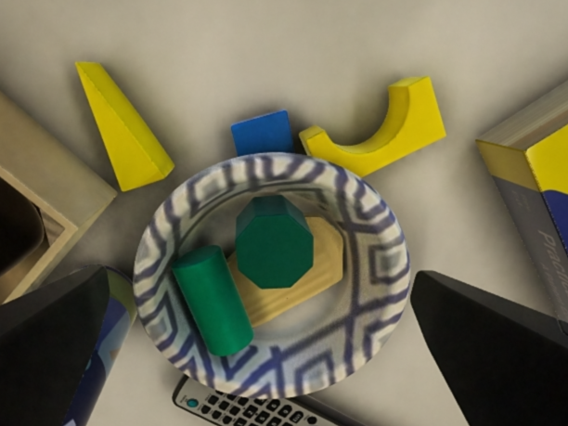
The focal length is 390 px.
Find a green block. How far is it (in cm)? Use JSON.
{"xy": [203, 280], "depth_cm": 21.2}
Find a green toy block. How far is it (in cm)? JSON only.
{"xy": [268, 251], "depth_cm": 18.9}
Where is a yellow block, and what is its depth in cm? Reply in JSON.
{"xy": [123, 132], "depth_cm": 18.7}
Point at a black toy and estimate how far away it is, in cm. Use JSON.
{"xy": [3, 225], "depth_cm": 19.1}
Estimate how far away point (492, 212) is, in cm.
22.9
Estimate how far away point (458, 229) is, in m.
0.234
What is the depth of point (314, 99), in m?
0.206
